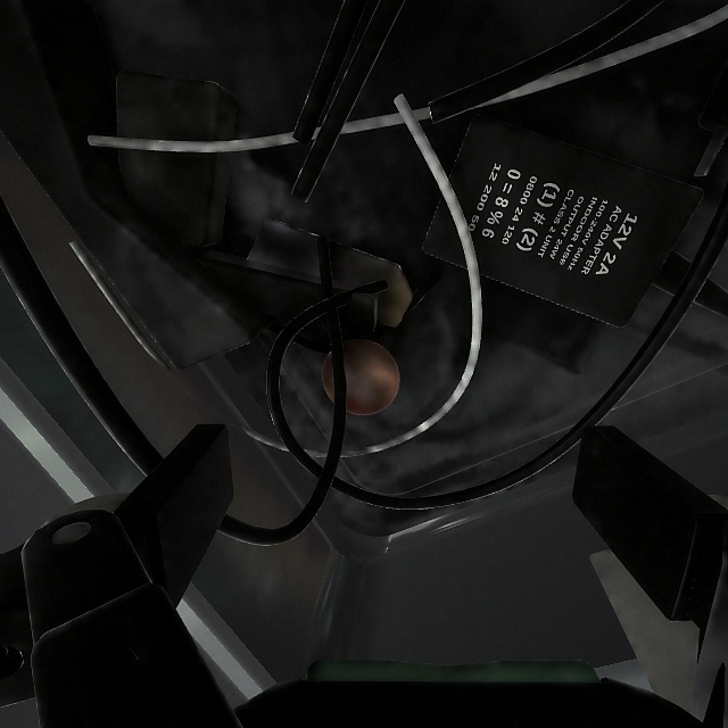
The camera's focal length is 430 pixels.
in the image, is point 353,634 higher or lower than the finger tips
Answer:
lower
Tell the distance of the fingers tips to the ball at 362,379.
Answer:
5.3 cm
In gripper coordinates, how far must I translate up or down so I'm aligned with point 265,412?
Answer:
3.9 cm down
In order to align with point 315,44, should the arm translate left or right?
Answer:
left
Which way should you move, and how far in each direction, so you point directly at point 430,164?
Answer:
1.2 cm to the right, 7.5 cm up
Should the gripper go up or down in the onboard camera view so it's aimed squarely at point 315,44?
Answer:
up
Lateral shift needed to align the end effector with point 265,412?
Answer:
6.3 cm to the left
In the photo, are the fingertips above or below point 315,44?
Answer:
below
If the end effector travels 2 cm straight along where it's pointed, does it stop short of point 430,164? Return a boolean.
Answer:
true
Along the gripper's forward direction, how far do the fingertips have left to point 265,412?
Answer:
10.9 cm
